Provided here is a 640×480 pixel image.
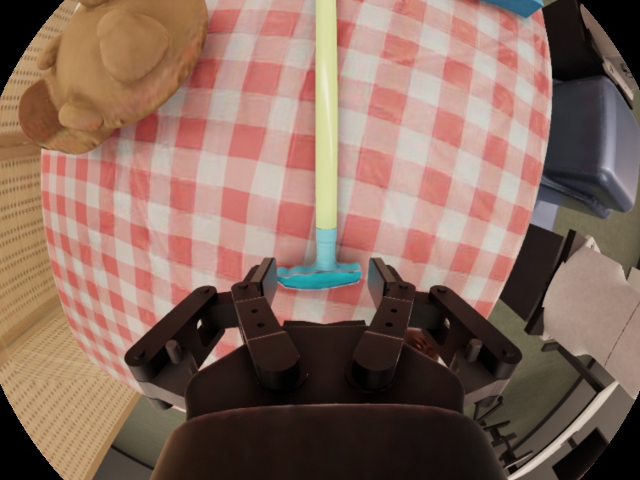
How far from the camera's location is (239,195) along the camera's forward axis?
211mm

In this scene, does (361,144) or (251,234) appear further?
(251,234)

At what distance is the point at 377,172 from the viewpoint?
204 millimetres

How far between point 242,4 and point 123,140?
0.19 metres

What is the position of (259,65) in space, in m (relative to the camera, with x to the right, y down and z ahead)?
(-0.055, -0.157, 0.175)

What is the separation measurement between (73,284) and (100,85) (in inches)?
13.96

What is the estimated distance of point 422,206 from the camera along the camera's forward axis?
21.3 centimetres

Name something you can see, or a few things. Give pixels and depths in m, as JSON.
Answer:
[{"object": "brown plush toy", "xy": [141, 59], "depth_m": 0.082}]

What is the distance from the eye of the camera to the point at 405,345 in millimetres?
72

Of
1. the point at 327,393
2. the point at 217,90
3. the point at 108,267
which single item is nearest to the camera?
the point at 327,393

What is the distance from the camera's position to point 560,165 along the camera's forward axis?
263mm

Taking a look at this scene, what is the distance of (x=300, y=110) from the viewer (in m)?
0.19

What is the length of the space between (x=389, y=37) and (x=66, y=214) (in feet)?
1.52

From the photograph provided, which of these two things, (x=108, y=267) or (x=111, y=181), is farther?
(x=108, y=267)

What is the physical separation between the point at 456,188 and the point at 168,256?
0.31 m

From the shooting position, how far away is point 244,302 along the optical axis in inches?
3.45

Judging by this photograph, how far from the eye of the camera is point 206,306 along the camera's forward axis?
96 mm

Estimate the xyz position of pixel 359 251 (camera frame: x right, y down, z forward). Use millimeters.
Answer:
(37, 10, 226)
